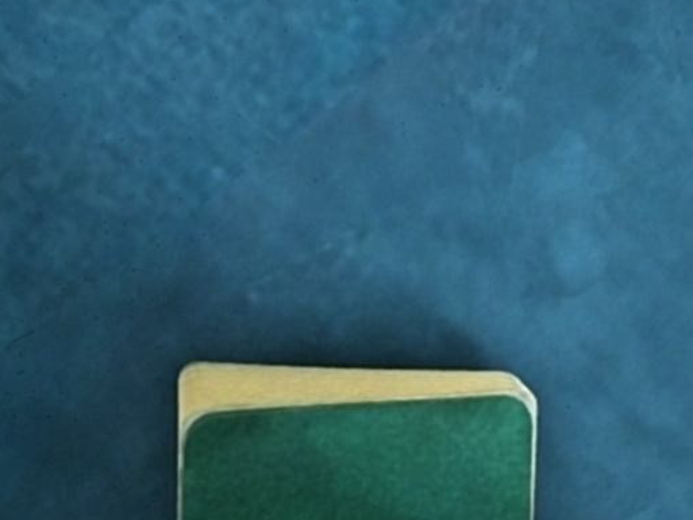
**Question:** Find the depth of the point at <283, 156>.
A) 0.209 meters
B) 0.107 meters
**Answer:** A

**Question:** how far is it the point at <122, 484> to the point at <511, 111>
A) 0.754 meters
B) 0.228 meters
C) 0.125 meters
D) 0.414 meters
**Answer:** C

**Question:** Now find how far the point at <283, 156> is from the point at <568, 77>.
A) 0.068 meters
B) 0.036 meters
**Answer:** A

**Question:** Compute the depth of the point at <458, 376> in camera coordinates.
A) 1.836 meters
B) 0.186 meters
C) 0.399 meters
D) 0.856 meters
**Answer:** B

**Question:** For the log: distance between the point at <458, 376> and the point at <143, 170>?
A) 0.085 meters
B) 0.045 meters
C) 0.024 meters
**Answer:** A

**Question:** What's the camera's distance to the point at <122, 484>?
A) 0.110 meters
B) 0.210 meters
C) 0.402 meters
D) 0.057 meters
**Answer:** B

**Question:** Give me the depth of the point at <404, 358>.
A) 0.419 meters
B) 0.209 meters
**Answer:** B

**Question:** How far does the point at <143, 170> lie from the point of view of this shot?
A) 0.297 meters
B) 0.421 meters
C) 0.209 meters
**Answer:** C

